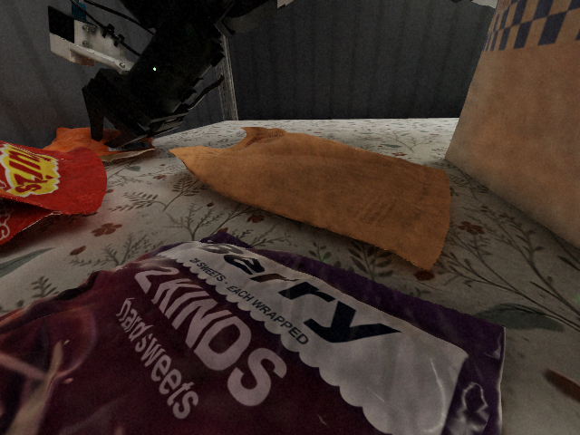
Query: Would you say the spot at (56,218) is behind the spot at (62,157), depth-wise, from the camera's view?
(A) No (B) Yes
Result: A
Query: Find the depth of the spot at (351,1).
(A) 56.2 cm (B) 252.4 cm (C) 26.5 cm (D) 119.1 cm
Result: A
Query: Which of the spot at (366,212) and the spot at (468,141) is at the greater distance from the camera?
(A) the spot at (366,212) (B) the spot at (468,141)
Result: B
